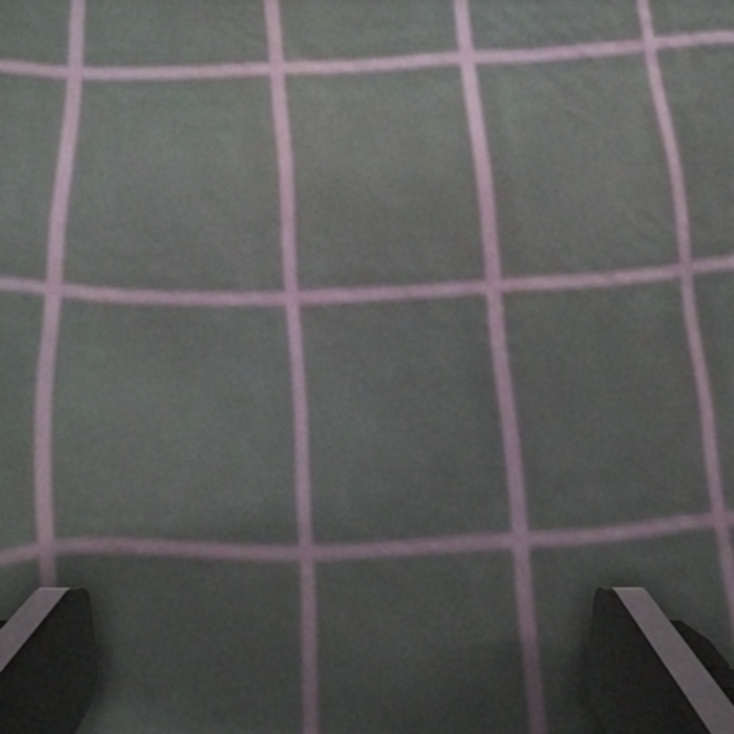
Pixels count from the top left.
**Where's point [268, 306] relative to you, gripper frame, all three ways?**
1.6 cm left, 5.2 cm up, 2.5 cm forward.

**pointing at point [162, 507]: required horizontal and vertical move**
3.5 cm left, 1.6 cm up.

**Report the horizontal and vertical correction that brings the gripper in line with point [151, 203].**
4.0 cm left, 7.3 cm up.

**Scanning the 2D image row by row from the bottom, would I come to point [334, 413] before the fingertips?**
No.

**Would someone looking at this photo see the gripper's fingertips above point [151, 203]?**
No.

